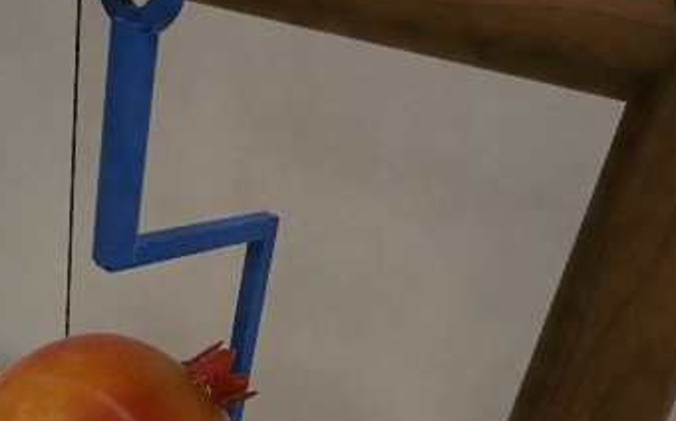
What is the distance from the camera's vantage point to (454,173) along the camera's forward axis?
0.27 m

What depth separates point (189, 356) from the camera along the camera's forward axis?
0.36m

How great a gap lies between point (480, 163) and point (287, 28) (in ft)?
0.32

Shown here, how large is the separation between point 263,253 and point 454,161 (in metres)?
0.10

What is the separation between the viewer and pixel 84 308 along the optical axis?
0.39 meters

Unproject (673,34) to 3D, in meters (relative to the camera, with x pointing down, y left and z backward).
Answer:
(-0.027, -0.053, -0.115)

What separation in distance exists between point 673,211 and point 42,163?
347mm

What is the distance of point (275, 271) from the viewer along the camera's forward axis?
1.052 ft

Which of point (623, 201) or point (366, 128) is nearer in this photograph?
point (623, 201)

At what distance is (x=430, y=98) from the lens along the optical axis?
27.0 cm

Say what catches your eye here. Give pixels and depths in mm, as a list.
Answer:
- tree (625,292): 121 mm
- blue hanging holder (122,223): 155 mm

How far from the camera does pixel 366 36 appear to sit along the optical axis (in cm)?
14.7

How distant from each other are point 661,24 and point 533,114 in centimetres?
13.9

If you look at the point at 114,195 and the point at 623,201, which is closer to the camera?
the point at 623,201

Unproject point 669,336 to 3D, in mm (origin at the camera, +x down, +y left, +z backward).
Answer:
(22, -57, -121)

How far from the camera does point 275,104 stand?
304 mm

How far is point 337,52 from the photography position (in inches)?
11.24
